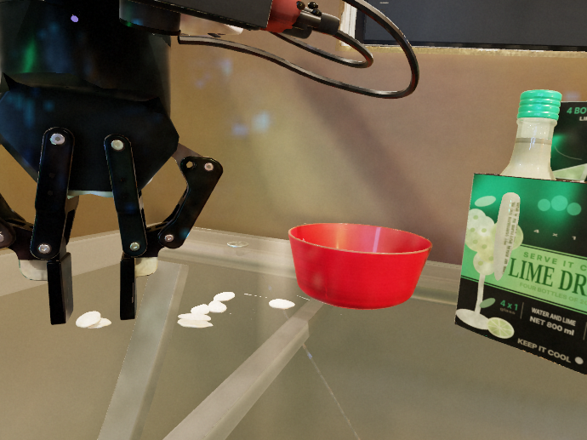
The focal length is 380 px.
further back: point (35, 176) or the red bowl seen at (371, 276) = The red bowl seen at (371, 276).
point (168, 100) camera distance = 236 millimetres.
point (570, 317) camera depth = 199 millimetres.
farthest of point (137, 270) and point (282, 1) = Point (137, 270).
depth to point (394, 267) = 267 millimetres.
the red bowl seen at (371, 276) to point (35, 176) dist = 200 millimetres.
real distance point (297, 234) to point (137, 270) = 134 millimetres.
